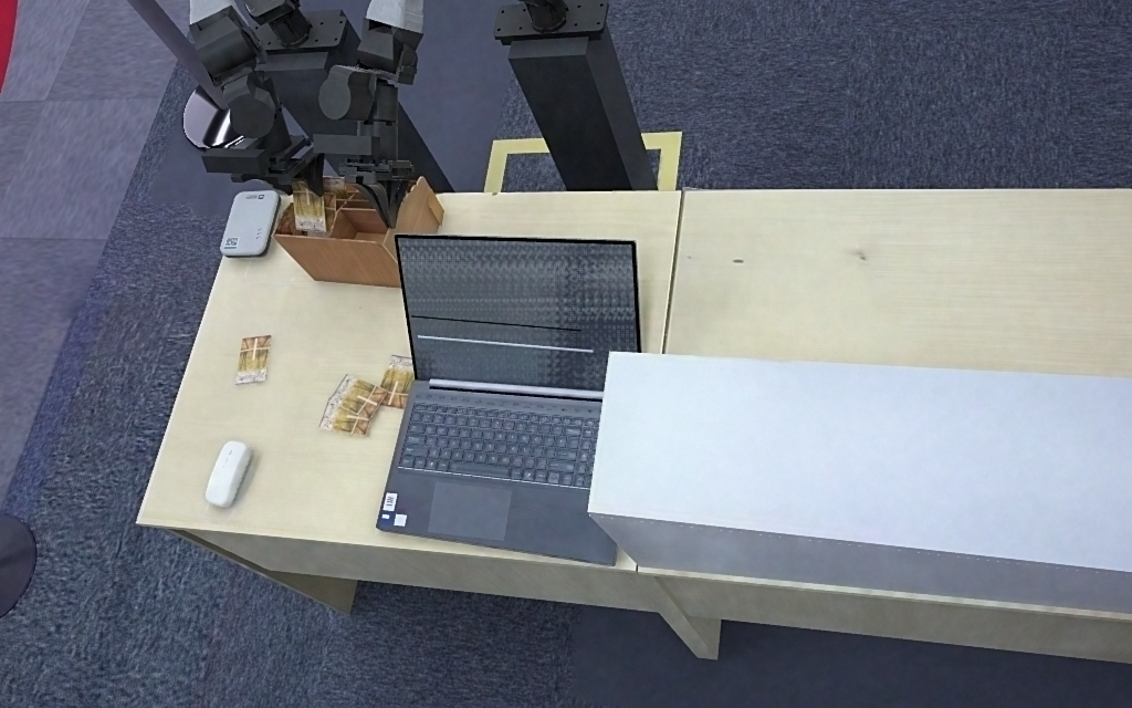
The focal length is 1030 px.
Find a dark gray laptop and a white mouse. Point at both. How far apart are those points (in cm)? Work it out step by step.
Dark gray laptop: pixel (457, 457), depth ≈ 150.4 cm
White mouse: pixel (220, 493), depth ≈ 156.9 cm
Gap across the image ≈ 37.1 cm
Depth gap = 156.9 - 150.4 = 6.5 cm
Distance = sqrt(gap across the image^2 + depth gap^2) = sqrt(37.1^2 + 6.5^2) = 37.7 cm
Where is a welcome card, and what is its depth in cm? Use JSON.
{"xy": [260, 352], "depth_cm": 169.1}
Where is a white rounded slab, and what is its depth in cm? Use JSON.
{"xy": [253, 220], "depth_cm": 178.3}
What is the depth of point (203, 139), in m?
2.97
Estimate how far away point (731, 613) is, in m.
1.62
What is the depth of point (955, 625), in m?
1.45
